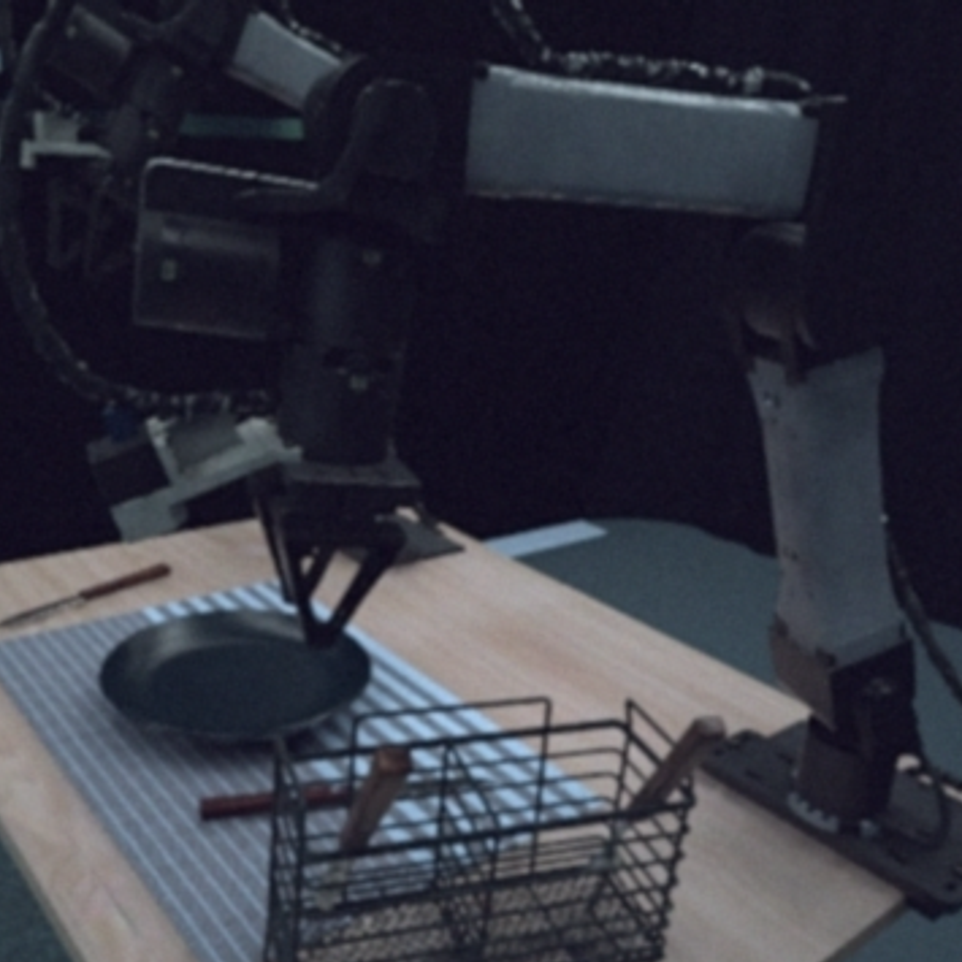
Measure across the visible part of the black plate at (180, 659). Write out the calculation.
Actual size ≈ 20.8 cm
Opposite edges: (98, 676), (370, 676)
Size in the image = 370 − 98 = 272 px
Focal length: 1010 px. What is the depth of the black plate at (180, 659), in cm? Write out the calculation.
Distance = focal length × actual size / size in the image = 1010 × 20.8 / 272 = 77.2 cm
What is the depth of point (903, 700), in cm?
62.5
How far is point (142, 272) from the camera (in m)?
0.427
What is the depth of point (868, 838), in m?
0.674
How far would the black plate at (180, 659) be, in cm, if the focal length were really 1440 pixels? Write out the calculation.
Distance = focal length × actual size / size in the image = 1440 × 20.8 / 272 = 110.1 cm
